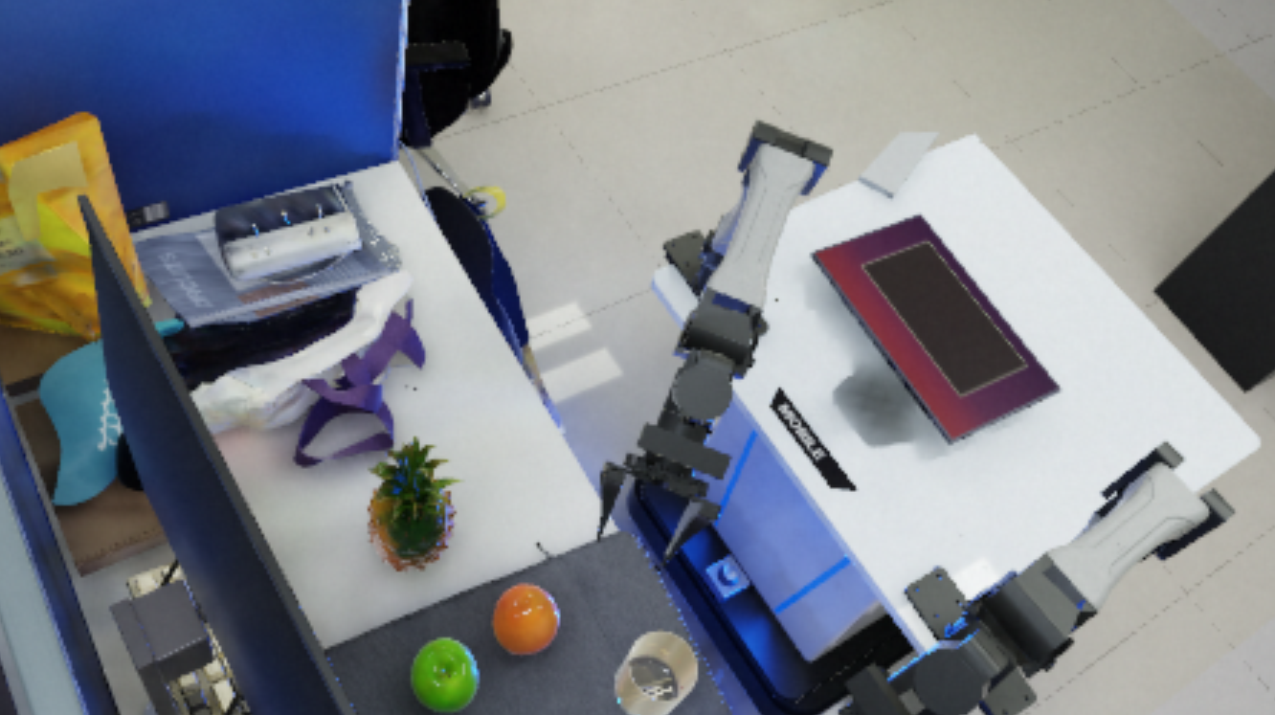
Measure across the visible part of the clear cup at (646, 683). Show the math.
Real size ≈ 10.2 cm
Endpoints: (623, 707), (687, 643)
Size in pixels = √((687 − 623)² + (707 − 643)²) = 91 px
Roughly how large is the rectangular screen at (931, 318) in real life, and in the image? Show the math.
Real size ≈ 35.3 cm
Endpoints: (867, 232), (1006, 418)
Size in pixels = √((1006 − 867)² + (418 − 232)²) = 232 px
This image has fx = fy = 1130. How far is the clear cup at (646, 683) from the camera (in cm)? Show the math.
Distance from the camera = focal length × real size ÷ size in pixels = 1130 × 10.2 ÷ 91 = 126.7 cm
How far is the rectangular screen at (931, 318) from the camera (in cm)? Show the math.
Distance from the camera = focal length × real size ÷ size in pixels = 1130 × 35.3 ÷ 232 = 171.9 cm
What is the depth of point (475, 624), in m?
1.316
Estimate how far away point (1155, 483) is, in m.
1.073
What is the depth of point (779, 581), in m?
2.003
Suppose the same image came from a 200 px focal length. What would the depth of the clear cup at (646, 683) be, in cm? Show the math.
Distance from the camera = focal length × real size ÷ size in pixels = 200 × 10.2 ÷ 91 = 22.4 cm
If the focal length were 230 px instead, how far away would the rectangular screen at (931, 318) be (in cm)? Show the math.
Distance from the camera = focal length × real size ÷ size in pixels = 230 × 35.3 ÷ 232 = 35.0 cm
